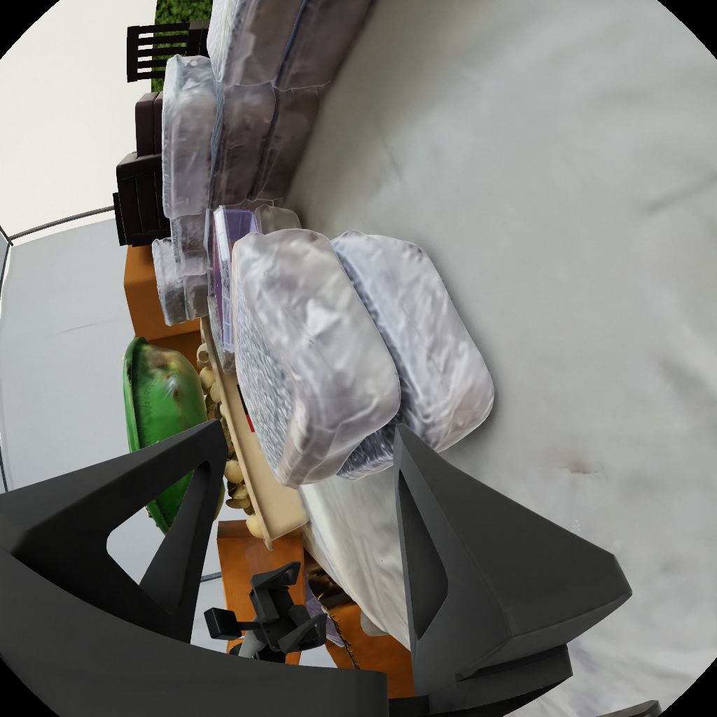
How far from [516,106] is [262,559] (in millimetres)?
787

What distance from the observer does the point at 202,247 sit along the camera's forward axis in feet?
1.100

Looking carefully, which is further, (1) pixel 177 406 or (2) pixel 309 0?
(1) pixel 177 406

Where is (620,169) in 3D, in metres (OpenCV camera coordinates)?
(0.072, -0.052, 0.057)

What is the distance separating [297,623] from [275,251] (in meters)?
0.469

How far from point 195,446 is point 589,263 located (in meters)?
0.126

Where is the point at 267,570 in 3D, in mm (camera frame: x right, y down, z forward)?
(-203, 472, 589)

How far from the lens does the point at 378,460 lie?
0.142 m

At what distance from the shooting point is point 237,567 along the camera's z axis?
1.862ft

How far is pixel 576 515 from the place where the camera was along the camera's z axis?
0.090 m

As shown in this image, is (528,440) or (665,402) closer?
(665,402)

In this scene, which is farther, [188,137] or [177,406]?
[177,406]

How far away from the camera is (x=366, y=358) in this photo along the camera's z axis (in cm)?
10.4

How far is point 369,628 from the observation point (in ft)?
1.111

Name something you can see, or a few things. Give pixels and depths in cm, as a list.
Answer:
- translucent rounded block (173,304): 43.8 cm

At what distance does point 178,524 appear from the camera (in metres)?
0.075

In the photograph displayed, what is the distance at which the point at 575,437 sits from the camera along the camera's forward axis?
9.0 centimetres

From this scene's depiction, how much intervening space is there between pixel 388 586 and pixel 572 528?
0.248m
